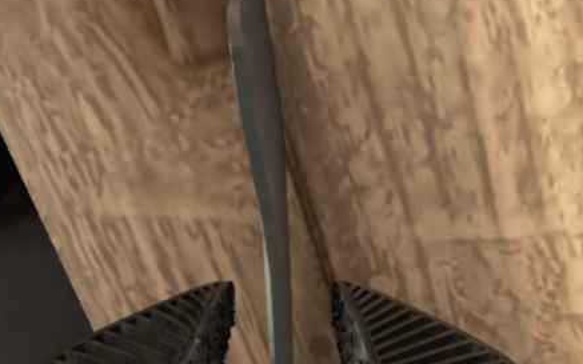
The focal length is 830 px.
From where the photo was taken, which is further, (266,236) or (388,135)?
(388,135)

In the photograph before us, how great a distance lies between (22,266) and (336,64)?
33.63 inches

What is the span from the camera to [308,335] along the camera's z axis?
25.0cm

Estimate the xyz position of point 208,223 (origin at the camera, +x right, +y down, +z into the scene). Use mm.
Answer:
(-24, 12, 237)

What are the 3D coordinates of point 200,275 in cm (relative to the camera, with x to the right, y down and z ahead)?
(-2.7, 2.8, 24.4)

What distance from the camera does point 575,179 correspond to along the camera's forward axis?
21.8 cm

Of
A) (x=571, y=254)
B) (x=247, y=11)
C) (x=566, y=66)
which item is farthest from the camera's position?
(x=571, y=254)

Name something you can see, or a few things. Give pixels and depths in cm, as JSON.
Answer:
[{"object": "dark grey sheet", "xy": [259, 87], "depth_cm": 17.8}]

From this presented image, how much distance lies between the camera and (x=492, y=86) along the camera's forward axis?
20.8 cm

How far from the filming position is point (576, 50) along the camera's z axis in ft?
0.669

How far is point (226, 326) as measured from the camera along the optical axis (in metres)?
0.176

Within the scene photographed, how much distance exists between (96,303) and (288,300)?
61mm

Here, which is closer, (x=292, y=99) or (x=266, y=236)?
(x=266, y=236)

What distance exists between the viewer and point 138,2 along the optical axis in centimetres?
21.2

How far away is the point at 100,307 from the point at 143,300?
0.045 feet

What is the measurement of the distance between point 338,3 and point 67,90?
77 millimetres

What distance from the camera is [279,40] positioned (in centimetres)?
20.4

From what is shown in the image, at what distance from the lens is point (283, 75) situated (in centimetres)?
20.8
